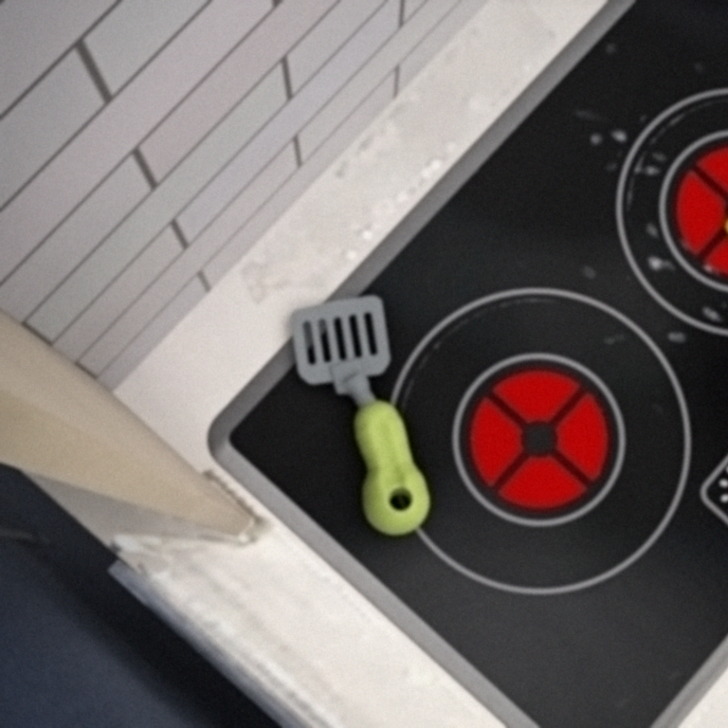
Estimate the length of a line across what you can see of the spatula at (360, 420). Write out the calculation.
Physical size ≈ 8.8 cm
Endpoints: (331, 301), (387, 532)
Size in pixels = √((387 - 331)² + (532 - 301)²) = 238 px
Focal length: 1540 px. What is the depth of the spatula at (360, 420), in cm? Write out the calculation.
Distance = focal length · physical size / size in pixels = 1540 · 8.8 / 238 = 56.9 cm
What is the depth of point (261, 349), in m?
0.561
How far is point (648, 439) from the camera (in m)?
0.566
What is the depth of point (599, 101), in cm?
58.2
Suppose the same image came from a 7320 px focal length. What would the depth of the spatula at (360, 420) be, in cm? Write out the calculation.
Distance = focal length · physical size / size in pixels = 7320 · 8.8 / 238 = 270.7 cm
